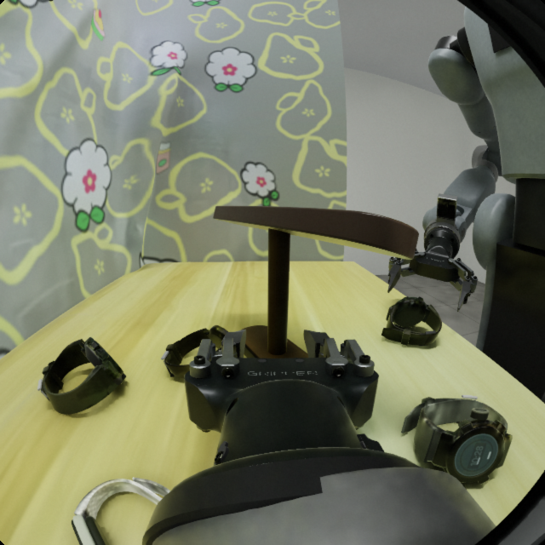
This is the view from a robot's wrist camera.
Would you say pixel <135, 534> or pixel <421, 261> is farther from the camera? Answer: pixel <421, 261>
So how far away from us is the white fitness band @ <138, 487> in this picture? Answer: 10.0 cm
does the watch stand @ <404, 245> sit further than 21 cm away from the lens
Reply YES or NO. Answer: NO
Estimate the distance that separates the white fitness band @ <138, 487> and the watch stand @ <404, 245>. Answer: 19.5 cm
